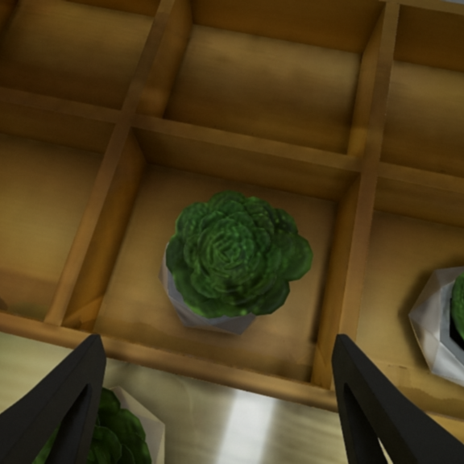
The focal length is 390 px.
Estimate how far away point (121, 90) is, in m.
0.269
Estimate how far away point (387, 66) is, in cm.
22.2
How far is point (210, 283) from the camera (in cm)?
18.2
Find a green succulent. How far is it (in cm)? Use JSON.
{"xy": [242, 253], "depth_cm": 18.1}
